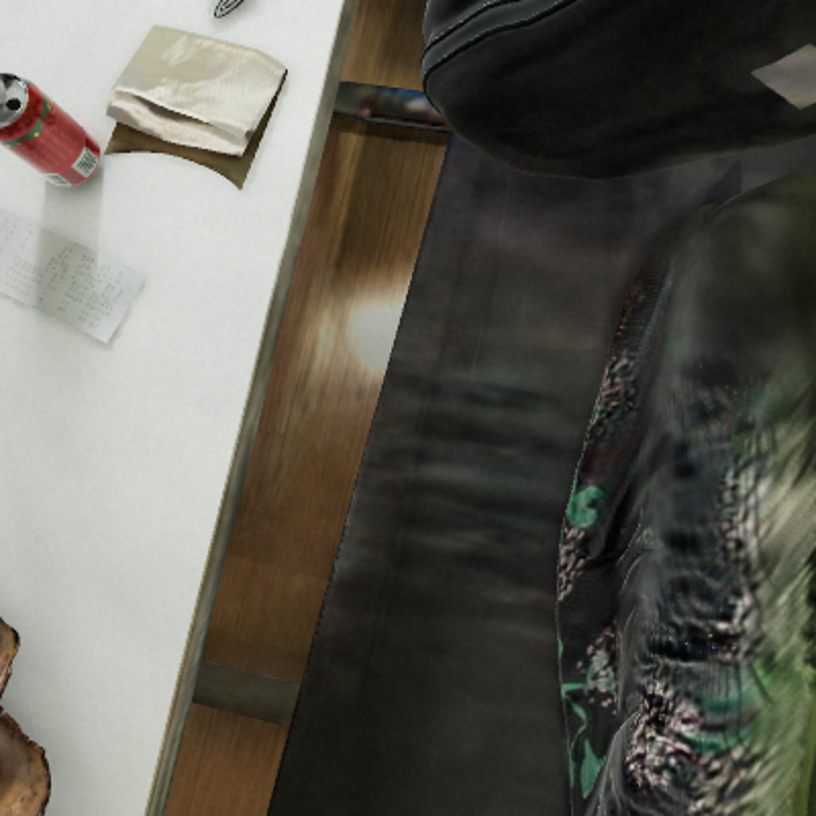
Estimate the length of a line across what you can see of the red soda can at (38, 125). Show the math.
Real span ≈ 6.4 cm
Opposite edges: (13, 154), (57, 104)
Apparent span = √((57 − 13)² + (154 − 104)²) = 67 px
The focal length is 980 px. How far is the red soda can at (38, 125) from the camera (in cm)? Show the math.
Distance = focal length × real span / apparent span = 980 × 6.4 / 67 = 93.6 cm
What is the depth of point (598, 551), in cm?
102.3
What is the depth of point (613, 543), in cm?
101.8
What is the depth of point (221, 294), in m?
0.96
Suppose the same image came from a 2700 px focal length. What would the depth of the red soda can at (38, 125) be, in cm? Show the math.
Distance = focal length × real span / apparent span = 2700 × 6.4 / 67 = 257.9 cm
